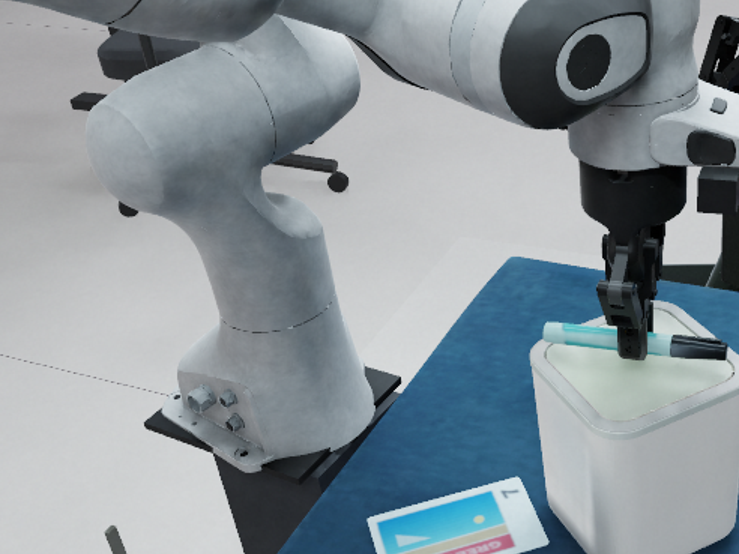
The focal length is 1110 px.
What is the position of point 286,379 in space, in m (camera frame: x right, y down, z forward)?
(-0.076, 0.095, 1.039)

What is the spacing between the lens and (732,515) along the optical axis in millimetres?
877

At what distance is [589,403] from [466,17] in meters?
0.319

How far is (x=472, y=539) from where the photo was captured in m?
0.941

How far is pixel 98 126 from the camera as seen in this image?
0.880m

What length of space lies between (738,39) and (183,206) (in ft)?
1.568

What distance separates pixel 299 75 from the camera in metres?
0.935

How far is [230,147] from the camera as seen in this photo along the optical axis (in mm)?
901

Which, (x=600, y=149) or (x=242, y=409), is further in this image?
(x=242, y=409)

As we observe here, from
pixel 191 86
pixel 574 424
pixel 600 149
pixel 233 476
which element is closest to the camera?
pixel 600 149

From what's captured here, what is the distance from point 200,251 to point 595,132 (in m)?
0.411

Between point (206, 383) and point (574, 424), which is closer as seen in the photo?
point (574, 424)

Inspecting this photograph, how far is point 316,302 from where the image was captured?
101.9cm

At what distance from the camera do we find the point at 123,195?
0.896 metres

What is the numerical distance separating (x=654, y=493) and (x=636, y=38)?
1.183 ft

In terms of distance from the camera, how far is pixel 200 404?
42.87 inches

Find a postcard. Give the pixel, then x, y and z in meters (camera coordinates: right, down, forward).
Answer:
(502,524), at (0.115, 0.216, 0.950)

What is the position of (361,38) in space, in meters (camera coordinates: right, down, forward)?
(-0.004, -0.148, 0.700)
